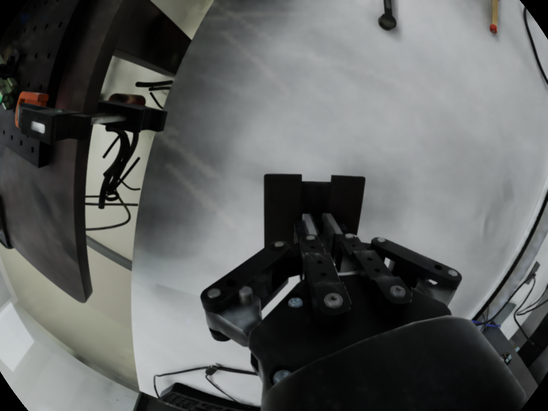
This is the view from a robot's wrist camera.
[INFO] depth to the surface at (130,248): 43.1 inches.
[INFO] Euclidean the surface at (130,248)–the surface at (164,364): 38.1 inches.
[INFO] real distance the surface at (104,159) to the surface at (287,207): 47.4 inches.
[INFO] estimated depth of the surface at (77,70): 3.6 inches.
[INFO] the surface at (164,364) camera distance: 13.7 inches.
